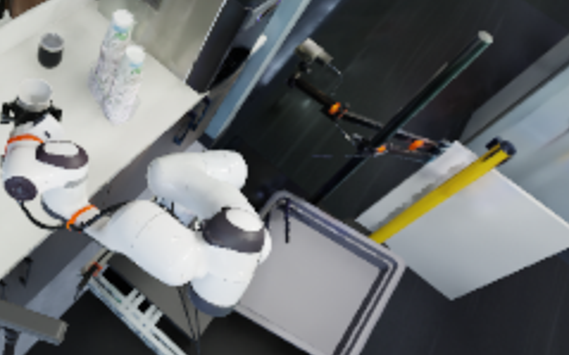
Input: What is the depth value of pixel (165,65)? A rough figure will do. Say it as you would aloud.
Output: Six feet.
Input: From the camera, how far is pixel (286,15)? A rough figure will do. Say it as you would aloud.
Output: Seven feet.
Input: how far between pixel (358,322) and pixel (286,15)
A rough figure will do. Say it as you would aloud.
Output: Four feet.
